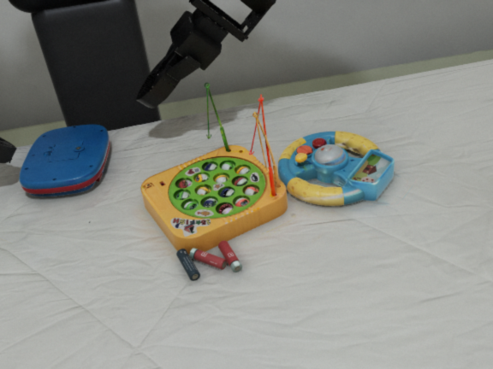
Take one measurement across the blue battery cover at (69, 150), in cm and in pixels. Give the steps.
Actual size ~ 5.2 cm
Opposite edges: (52, 153), (84, 149)
Size in the image = sqrt((84 - 52)**2 + (153 - 149)**2) = 32 px
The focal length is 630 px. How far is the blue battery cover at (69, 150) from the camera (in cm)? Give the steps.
Distance = focal length * actual size / size in the image = 630 * 5.2 / 32 = 102.4 cm
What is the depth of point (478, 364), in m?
0.668
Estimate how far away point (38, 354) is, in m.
0.724
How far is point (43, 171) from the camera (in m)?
0.952
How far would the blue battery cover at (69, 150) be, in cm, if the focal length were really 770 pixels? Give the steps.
Distance = focal length * actual size / size in the image = 770 * 5.2 / 32 = 125.1 cm
